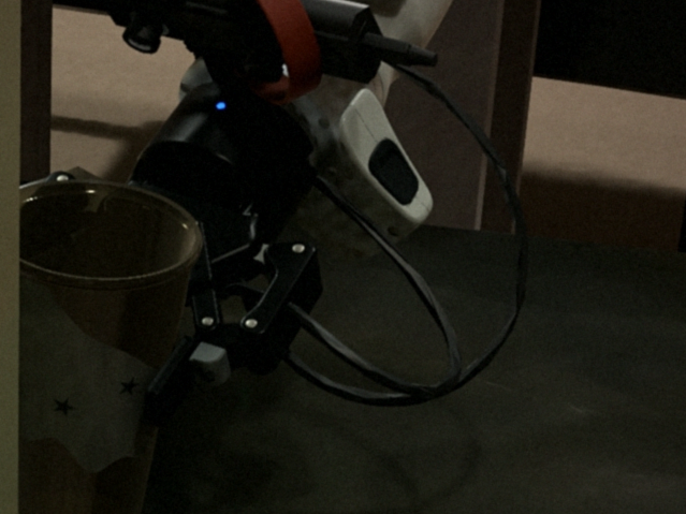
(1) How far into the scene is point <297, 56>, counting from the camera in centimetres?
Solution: 99 centimeters
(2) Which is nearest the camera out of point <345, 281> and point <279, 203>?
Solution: point <279, 203>
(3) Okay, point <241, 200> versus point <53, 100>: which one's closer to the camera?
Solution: point <241, 200>
